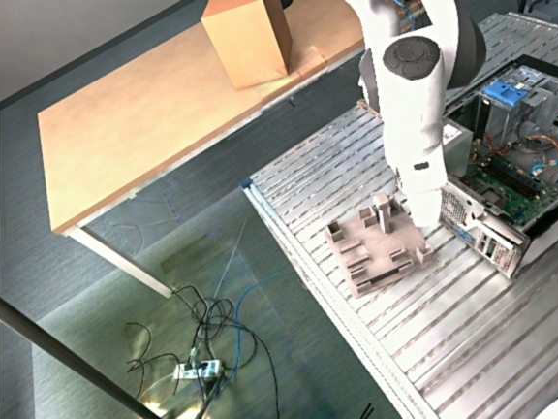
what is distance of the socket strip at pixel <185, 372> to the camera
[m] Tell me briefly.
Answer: The socket strip at pixel <185, 372> lies at roughly 1.71 m from the camera.
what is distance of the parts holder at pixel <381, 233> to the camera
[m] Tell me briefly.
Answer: The parts holder at pixel <381, 233> lies at roughly 0.85 m from the camera.
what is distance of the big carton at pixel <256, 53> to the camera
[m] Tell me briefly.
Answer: The big carton at pixel <256, 53> lies at roughly 1.48 m from the camera.
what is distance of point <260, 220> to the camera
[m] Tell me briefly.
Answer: Point <260, 220> lies at roughly 2.15 m from the camera.
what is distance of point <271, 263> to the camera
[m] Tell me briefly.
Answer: Point <271, 263> lies at roughly 1.95 m from the camera.
